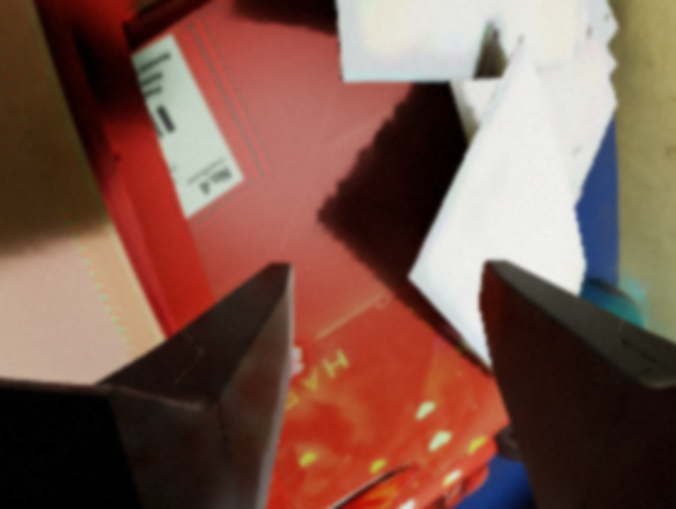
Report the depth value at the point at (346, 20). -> About 12.8 centimeters.
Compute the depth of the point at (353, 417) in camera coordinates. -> About 23.1 centimeters.
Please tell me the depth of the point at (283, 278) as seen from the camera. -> About 9.8 centimeters.
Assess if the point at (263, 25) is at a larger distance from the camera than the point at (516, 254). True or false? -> False.
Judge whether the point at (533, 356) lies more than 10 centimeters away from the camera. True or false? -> False.
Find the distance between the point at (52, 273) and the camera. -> About 11.7 centimeters.
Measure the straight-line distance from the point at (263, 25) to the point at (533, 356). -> About 11.0 centimeters.
